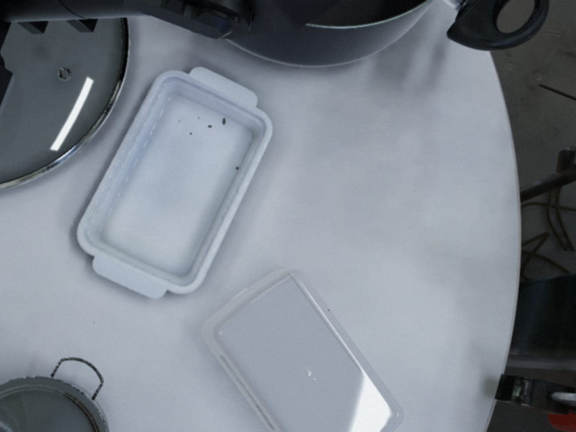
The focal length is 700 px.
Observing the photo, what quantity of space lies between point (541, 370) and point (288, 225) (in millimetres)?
962

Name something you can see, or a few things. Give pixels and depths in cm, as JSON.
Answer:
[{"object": "white rectangular tray", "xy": [179, 144], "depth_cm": 55.8}, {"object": "white rectangular container", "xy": [319, 388], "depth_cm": 48.3}]

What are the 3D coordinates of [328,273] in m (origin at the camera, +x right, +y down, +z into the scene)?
(0.033, 0.046, 0.564)

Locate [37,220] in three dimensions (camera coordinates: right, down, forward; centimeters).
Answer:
(-19.0, 0.3, 53.3)

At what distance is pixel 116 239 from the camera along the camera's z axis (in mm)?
537

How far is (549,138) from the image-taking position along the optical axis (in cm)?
142.9

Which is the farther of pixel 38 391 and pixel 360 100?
pixel 360 100

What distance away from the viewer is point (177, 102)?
564 millimetres

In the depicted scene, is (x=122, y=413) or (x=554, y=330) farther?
(x=554, y=330)

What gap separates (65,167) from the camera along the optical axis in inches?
21.38

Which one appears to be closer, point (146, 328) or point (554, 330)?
point (146, 328)

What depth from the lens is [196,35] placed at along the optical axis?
579 millimetres

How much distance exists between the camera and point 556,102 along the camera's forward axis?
56.91 inches

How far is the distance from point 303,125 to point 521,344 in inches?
15.10

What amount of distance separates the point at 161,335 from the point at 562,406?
30.5 cm

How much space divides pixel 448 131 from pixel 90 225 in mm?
307

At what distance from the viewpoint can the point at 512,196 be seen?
60.3 cm

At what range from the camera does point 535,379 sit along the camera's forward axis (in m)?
0.52
